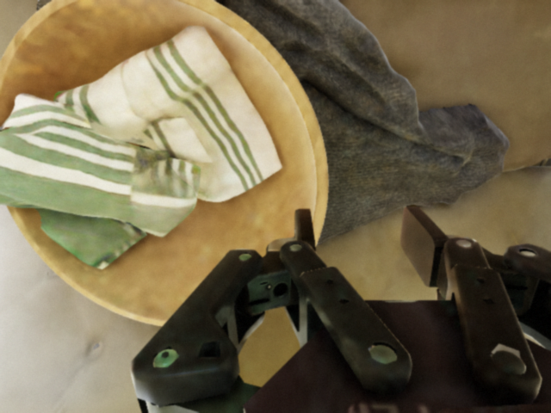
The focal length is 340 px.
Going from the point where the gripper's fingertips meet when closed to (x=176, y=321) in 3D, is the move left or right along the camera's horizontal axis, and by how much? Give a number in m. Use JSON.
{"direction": "left", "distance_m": 0.066}

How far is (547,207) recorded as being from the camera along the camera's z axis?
1.546 feet

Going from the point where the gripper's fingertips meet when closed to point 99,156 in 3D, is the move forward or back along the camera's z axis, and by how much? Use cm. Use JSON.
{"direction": "forward", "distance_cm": 8.0}

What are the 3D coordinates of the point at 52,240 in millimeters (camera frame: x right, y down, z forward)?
(-210, 32, 319)

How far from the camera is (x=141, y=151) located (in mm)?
276

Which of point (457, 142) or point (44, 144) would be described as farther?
point (457, 142)

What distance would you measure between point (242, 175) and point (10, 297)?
36.7cm

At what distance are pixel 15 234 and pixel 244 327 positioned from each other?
53.1cm

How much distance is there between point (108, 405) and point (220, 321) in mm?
360

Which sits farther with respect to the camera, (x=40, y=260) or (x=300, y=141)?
(x=40, y=260)

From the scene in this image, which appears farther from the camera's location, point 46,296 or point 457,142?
point 46,296

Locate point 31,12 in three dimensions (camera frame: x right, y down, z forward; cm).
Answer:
(-28.3, -22.5, 39.2)

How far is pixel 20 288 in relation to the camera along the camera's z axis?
459mm

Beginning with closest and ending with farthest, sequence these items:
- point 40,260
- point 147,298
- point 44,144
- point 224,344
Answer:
1. point 224,344
2. point 44,144
3. point 147,298
4. point 40,260

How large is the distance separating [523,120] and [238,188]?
0.378 metres

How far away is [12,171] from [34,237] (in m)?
0.088

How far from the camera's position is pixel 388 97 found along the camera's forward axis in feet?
1.150

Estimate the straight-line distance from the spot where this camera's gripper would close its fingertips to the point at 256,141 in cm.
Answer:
19.1

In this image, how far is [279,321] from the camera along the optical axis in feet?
1.337

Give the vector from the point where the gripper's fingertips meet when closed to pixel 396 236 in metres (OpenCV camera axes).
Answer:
(0.129, 0.033, 0.301)

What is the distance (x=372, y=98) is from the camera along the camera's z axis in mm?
344

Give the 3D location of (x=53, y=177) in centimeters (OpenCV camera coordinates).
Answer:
(-16.5, -2.2, 25.2)

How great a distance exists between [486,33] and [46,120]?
1.464 ft

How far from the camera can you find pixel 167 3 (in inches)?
9.03

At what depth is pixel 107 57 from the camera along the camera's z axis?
0.974 feet

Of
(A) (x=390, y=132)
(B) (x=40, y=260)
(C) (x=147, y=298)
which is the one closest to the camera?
(C) (x=147, y=298)

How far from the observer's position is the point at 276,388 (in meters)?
0.074
